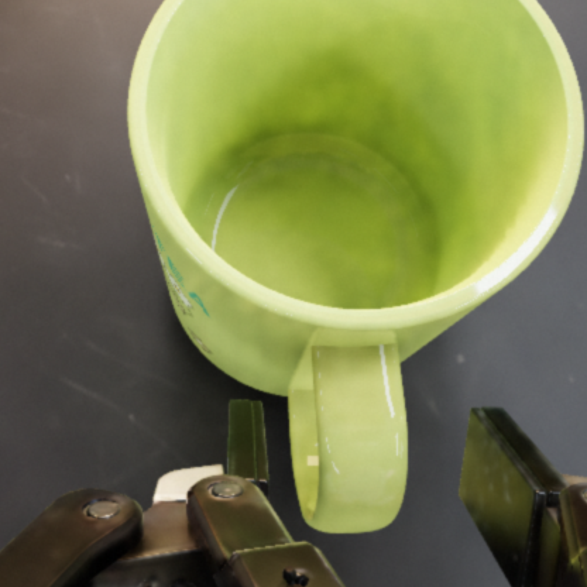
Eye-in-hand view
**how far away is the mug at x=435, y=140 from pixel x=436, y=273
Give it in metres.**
About 0.037 metres.

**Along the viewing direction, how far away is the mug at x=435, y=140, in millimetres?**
The mug at x=435, y=140 sits about 212 millimetres away.

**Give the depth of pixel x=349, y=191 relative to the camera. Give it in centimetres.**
About 23.9 centimetres.

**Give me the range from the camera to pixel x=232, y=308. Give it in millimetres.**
Around 150 millimetres.

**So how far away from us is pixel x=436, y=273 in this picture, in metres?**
Roughly 0.225 metres from the viewpoint.

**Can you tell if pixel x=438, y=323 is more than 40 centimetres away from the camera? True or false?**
false

